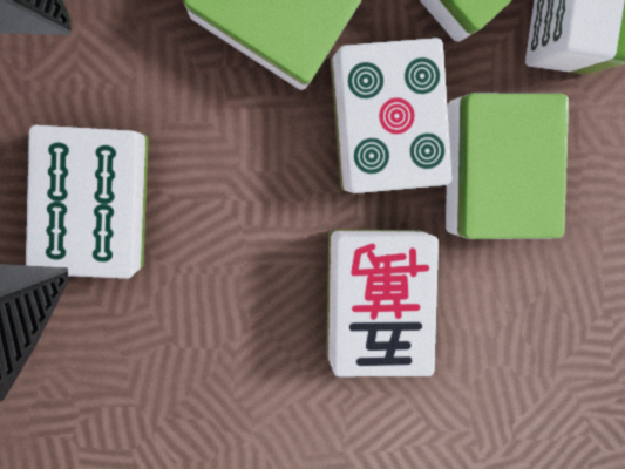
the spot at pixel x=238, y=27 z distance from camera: 9 inches
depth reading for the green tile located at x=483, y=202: 10 inches
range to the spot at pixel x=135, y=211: 9 inches
